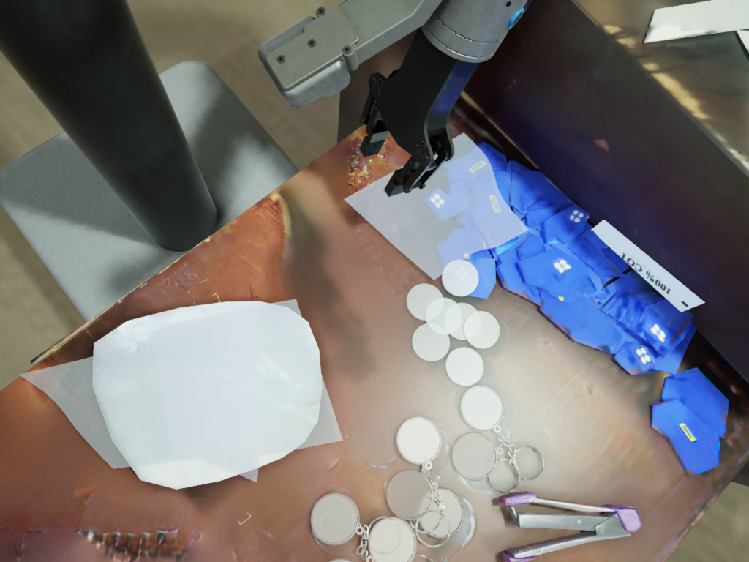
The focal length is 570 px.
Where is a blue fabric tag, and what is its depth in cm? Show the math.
Pixel: (633, 357)
Opposite edges: (621, 346), (654, 372)
Size in the image = sqrt((654 - 621)**2 + (372 - 346)**2) = 42 px
Actual size ~ 3.9 cm
Distance = focal length * actual size / size in the image = 570 * 3.9 / 42 = 52.9 cm
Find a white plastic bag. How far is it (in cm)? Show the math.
Pixel: (121, 380)
Opposite edges: (91, 357), (123, 467)
Size in the image = sqrt((123 - 91)**2 + (467 - 357)**2) = 115 px
Actual size ~ 9.9 cm
Distance = focal length * actual size / size in the image = 570 * 9.9 / 115 = 49.1 cm
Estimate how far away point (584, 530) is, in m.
0.49
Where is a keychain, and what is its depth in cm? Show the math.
Pixel: (419, 440)
Opposite edges: (400, 425), (438, 455)
Size in the image = sqrt((438 - 400)**2 + (455 - 425)**2) = 48 px
Actual size ~ 4.2 cm
Distance = focal length * actual size / size in the image = 570 * 4.2 / 48 = 49.9 cm
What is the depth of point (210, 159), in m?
1.10
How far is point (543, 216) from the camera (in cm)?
58.1
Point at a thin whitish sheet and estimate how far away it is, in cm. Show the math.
Pixel: (206, 413)
Opposite edges: (204, 315), (207, 461)
Size in the image = sqrt((207 - 204)**2 + (461 - 315)**2) = 146 px
Actual size ~ 12.6 cm
Distance = focal length * actual size / size in the image = 570 * 12.6 / 146 = 49.2 cm
